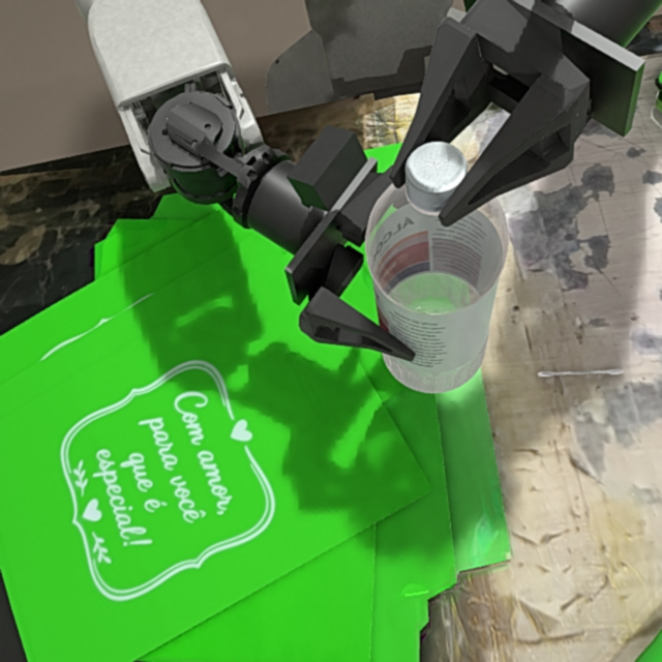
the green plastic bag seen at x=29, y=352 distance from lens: 0.756 m
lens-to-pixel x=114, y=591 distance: 0.636 m
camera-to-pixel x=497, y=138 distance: 0.318 m
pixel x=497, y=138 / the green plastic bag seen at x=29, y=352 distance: 0.613 m
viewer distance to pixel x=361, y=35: 0.884 m
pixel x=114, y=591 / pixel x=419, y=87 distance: 0.782 m
